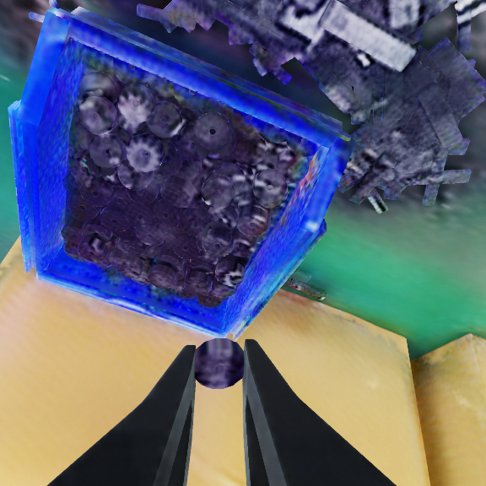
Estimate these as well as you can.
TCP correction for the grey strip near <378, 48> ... right: 2.4 inches, then up: 3.2 inches
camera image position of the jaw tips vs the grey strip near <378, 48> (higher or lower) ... lower
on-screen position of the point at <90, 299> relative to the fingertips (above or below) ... above
